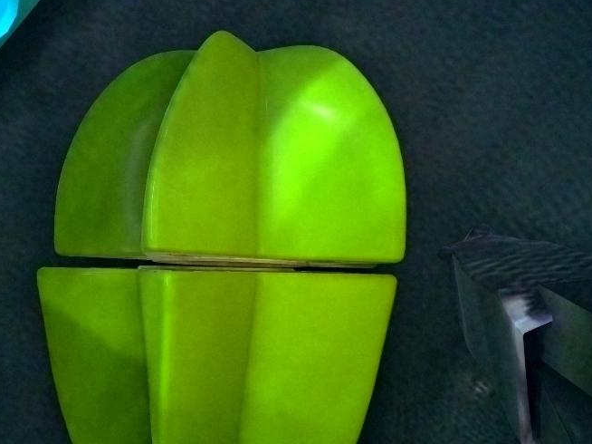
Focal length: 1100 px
gripper approach distance point x=410, y=71 (cm): 4
lateral correction for point x=116, y=265: left
hand lateral shift for point x=410, y=71 (cm): right by 4
Own-frame vertical end effector shift toward point x=410, y=71: up
side shift to align with point x=525, y=233 (cm): right by 5
